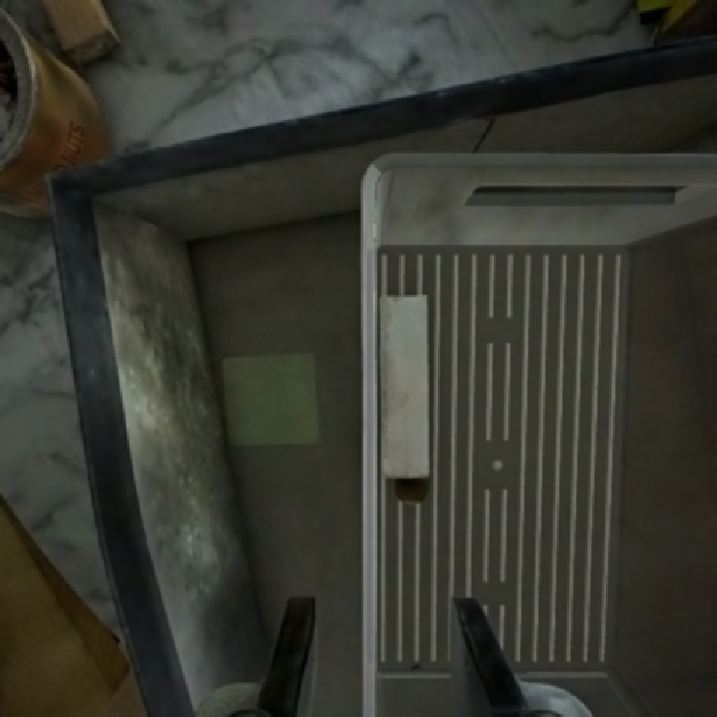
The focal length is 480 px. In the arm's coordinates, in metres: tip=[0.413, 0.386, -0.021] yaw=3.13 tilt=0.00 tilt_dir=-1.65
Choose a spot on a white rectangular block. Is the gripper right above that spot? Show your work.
White rectangular block: pixel (409, 412)
Where the gripper would land: (374, 519)
Offset right in the picture ~ 0.020 m
Offset up in the picture ~ 0.031 m
Picture right, in the arm's axes = (cos(yaw), sin(yaw)) = (cos(3.13), sin(3.13)) = (-1.000, 0.012)
Picture up, in the arm's axes = (-sin(yaw), cos(yaw)) = (-0.012, -1.000)
Move = offset right * picture right + offset up * picture up = 0.020 * (-1.000, 0.012) + 0.031 * (-0.012, -1.000) = (-0.020, -0.031) m
New position = tip + move = (0.413, 0.386) + (-0.020, -0.031) = (0.393, 0.355) m
Length of the move = sqrt((-0.020)**2 + (-0.031)**2) = 0.037 m
Lined up (within 0.02 m)? 0.037 >= 0.02, so no
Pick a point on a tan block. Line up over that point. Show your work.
Tan block: pixel (90, 37)
Where the gripper would land: (374, 519)
Offset right in the picture ~ -0.141 m
Offset up in the picture ~ 0.219 m
Picture right, in the arm's axes = (cos(yaw), sin(yaw)) = (cos(3.13), sin(3.13)) = (-1.000, 0.012)
Picture up, in the arm's axes = (-sin(yaw), cos(yaw)) = (-0.012, -1.000)
Move = offset right * picture right + offset up * picture up = -0.141 * (-1.000, 0.012) + 0.219 * (-0.012, -1.000) = (0.138, -0.221) m
New position = tip + move = (0.413, 0.386) + (0.138, -0.221) = (0.551, 0.165) m
Length of the move = sqrt(0.138**2 + (-0.221)**2) = 0.261 m
Lined up already (within 0.02 m)? 0.261 >= 0.02, so no
